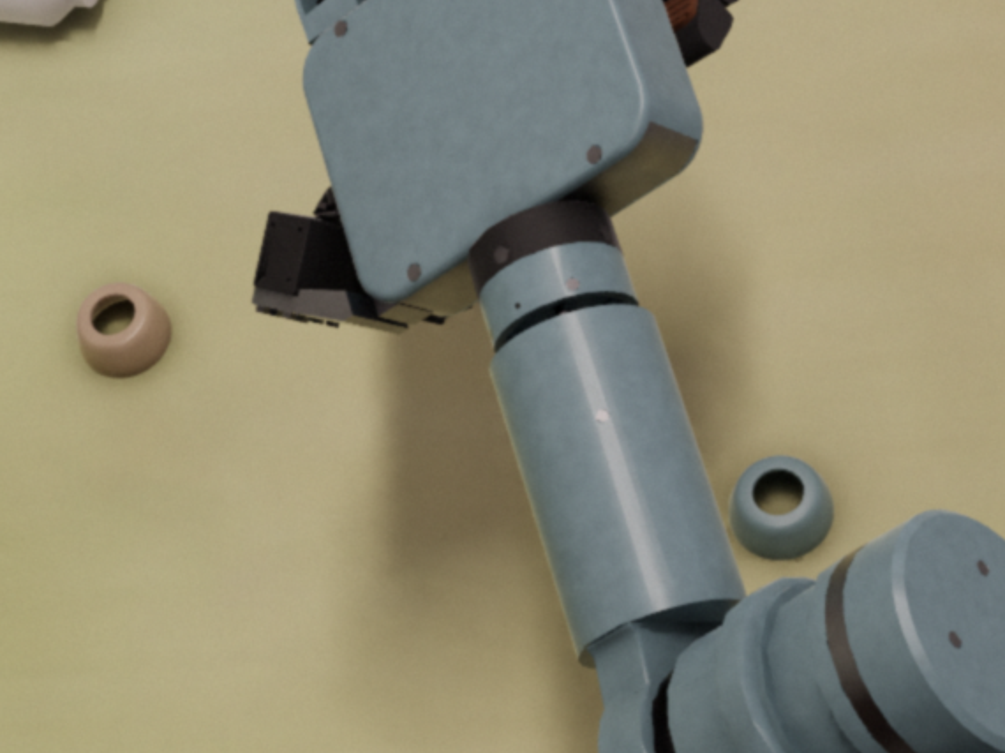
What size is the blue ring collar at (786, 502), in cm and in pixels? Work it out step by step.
True span ≈ 3.7 cm
Edges: (743, 546), (817, 472)
Span in the image = √((817 − 743)² + (546 − 472)²) = 105 px
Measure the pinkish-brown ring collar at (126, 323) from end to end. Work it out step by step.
True span ≈ 3.8 cm
Edges: (86, 364), (154, 296)
Span in the image = √((154 − 86)² + (364 − 296)²) = 96 px
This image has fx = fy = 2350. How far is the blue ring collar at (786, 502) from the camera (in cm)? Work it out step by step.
Distance = focal length × true span ÷ span in the image = 2350 × 3.7 ÷ 105 = 82.8 cm
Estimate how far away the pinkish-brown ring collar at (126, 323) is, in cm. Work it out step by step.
Distance = focal length × true span ÷ span in the image = 2350 × 3.8 ÷ 96 = 93.0 cm
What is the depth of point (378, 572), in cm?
86.8
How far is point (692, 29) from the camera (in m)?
0.692
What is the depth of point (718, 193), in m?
0.904
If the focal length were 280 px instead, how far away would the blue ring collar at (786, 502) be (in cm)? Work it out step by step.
Distance = focal length × true span ÷ span in the image = 280 × 3.7 ÷ 105 = 9.9 cm
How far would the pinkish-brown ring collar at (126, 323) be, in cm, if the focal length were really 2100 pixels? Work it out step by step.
Distance = focal length × true span ÷ span in the image = 2100 × 3.8 ÷ 96 = 83.1 cm
